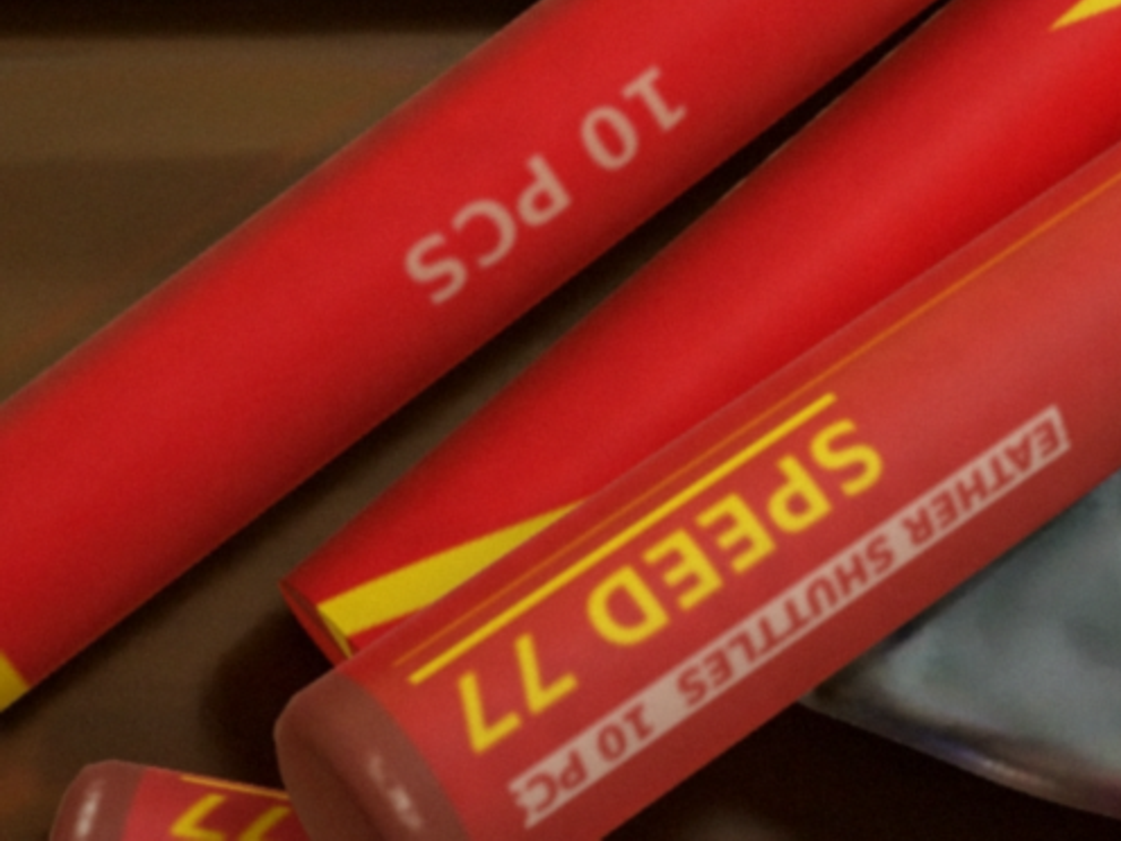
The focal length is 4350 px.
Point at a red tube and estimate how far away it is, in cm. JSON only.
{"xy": [120, 430], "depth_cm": 118.8}
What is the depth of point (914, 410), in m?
1.167
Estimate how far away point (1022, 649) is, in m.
1.195
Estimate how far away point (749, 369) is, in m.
1.213
